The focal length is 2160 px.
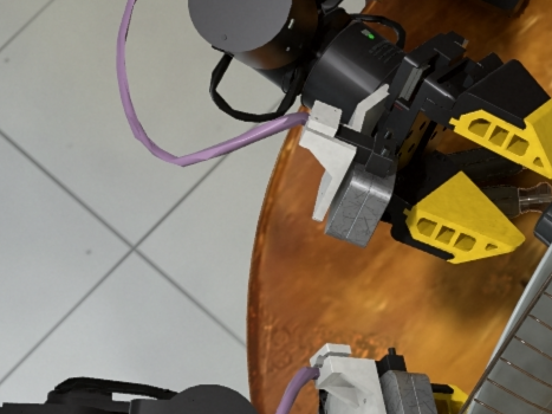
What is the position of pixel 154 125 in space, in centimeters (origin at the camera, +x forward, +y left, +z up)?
(247.4, 13.9, 9.3)

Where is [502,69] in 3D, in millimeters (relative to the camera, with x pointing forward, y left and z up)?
(1169, -123, 75)

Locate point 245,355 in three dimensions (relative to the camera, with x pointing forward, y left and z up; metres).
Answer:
(2.353, 0.033, -0.162)

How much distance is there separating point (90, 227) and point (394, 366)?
1.298m

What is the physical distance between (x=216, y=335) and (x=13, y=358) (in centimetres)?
22.7

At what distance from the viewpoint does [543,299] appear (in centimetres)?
101.7

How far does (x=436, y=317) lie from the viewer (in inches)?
61.33

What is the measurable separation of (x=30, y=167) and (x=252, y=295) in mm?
933

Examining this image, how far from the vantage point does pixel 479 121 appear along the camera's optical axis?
1.159 meters

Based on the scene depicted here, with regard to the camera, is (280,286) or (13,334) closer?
(280,286)

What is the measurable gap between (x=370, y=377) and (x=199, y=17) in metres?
0.213

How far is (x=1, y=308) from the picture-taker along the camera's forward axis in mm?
2408

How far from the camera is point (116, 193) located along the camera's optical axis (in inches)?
96.31

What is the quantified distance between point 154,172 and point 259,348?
90.7cm

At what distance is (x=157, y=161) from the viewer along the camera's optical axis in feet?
8.058

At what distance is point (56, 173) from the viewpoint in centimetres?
246.5

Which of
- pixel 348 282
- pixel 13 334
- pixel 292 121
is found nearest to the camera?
pixel 292 121

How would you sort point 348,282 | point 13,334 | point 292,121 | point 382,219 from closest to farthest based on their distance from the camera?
point 292,121 → point 382,219 → point 348,282 → point 13,334

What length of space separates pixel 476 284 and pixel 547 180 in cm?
9.7

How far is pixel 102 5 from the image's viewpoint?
2.543m

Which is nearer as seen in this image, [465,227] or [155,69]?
[465,227]

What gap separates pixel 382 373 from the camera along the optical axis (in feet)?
3.825

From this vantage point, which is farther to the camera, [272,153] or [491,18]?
[272,153]
